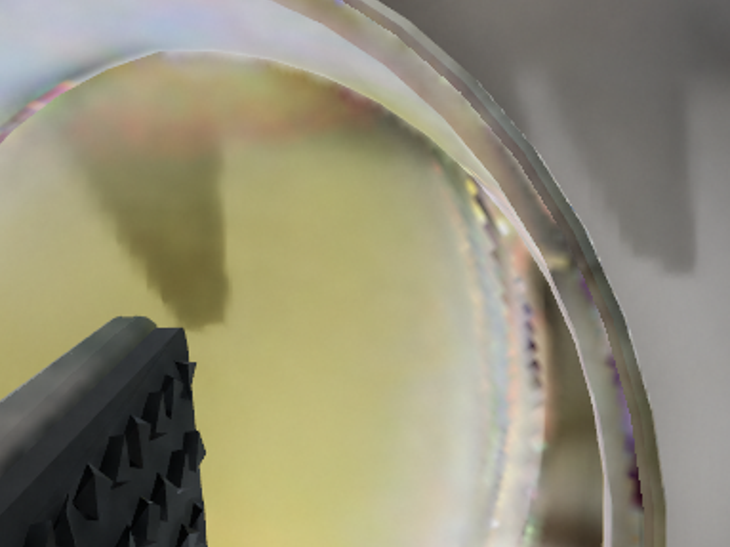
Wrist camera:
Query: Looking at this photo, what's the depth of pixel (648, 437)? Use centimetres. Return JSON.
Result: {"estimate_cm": 9.3}
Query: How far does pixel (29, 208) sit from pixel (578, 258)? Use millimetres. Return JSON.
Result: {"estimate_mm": 77}
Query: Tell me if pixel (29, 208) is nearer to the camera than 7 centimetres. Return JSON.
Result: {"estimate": false}
